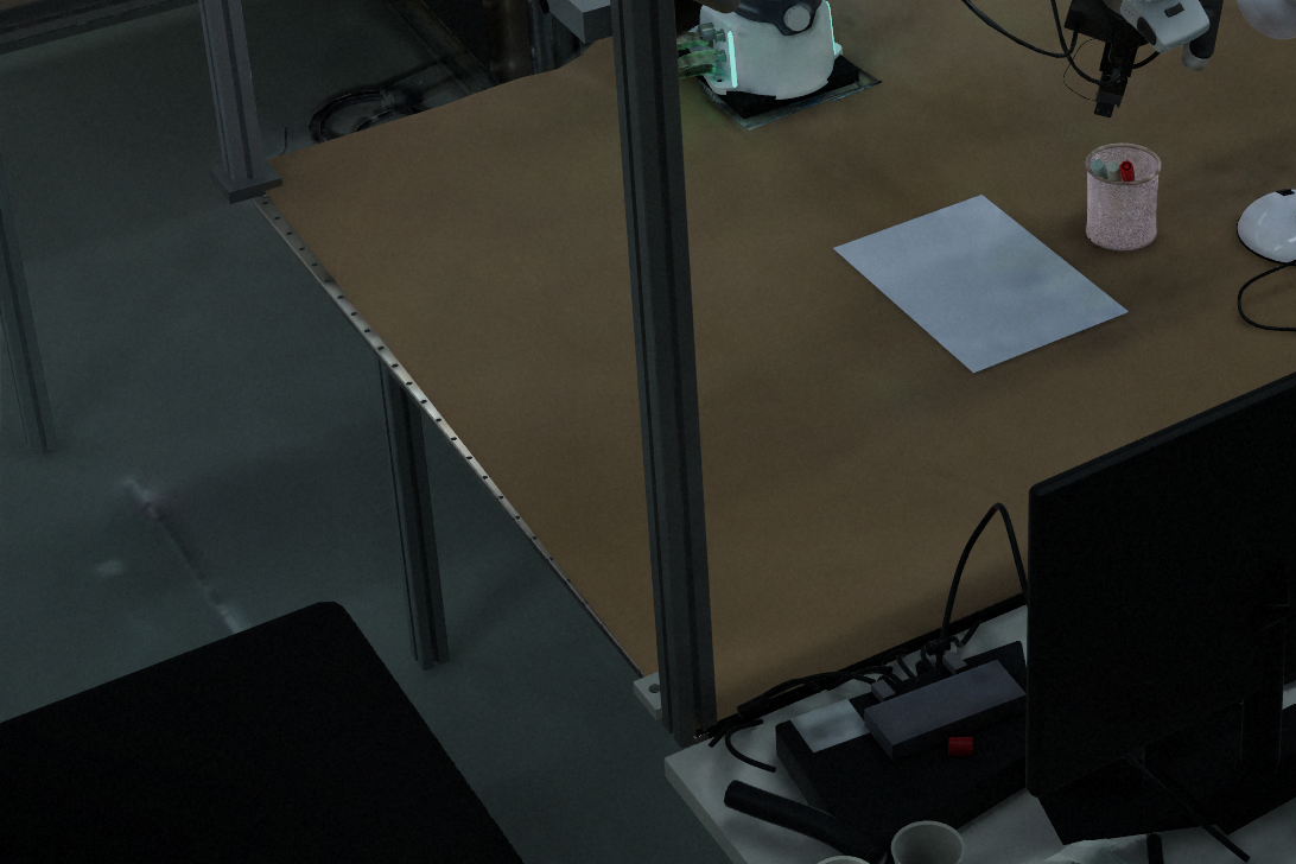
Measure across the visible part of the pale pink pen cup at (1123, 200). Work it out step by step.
Real span: about 12.7 cm
Opposite edges: (1123, 143), (1123, 251)
Span in the image = 251 - 143 = 108 px
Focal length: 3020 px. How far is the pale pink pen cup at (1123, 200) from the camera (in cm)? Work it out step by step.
Depth = focal length * real span / span in the image = 3020 * 12.7 / 108 = 355.1 cm
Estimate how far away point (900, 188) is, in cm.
367.5
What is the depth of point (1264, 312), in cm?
342.3
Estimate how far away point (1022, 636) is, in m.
2.983
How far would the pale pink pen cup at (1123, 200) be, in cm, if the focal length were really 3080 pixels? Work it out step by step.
Depth = focal length * real span / span in the image = 3080 * 12.7 / 108 = 362.2 cm
